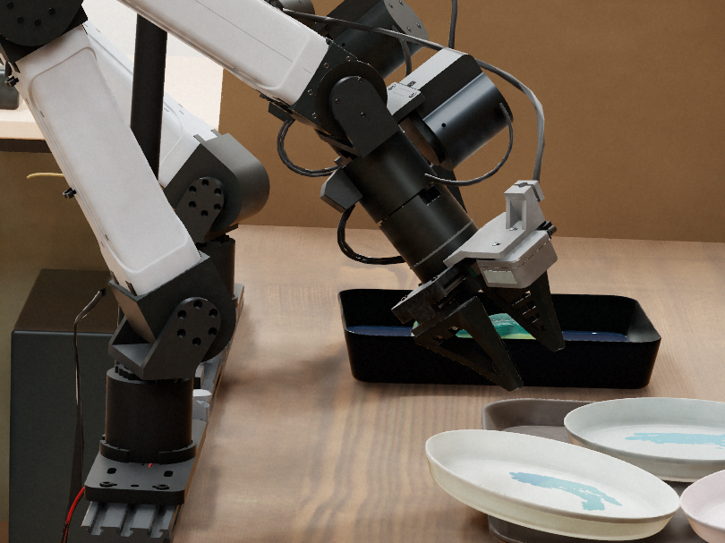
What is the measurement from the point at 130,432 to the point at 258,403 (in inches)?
12.61

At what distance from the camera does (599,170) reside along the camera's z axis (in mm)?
3162

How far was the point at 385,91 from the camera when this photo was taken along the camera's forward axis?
7.005 feet

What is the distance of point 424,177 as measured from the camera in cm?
216.4

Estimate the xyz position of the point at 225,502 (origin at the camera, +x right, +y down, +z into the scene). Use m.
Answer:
(-0.099, 0.166, 2.148)

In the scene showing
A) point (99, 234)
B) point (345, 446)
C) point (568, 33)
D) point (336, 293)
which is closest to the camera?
point (99, 234)

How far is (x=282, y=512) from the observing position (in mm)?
2129

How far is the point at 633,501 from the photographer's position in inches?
85.06

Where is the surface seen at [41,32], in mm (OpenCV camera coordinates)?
(-217, -161, 2014)

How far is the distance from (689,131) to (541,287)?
1.002 m

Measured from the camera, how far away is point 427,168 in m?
2.172

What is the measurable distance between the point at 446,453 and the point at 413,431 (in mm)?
207

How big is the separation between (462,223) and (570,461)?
19.4 centimetres

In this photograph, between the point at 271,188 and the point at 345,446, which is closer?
the point at 345,446

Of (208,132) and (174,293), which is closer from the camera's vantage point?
(174,293)

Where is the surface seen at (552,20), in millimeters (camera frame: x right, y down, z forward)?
(199, -263, 3129)

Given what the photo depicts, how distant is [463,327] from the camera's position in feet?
7.049

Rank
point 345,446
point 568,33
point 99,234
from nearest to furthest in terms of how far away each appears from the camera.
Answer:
point 99,234
point 345,446
point 568,33

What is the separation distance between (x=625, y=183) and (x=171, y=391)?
113.8cm

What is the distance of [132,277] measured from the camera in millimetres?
2093

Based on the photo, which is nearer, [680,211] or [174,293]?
[174,293]

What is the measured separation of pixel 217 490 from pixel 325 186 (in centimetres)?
23.5

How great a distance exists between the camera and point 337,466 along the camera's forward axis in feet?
7.392
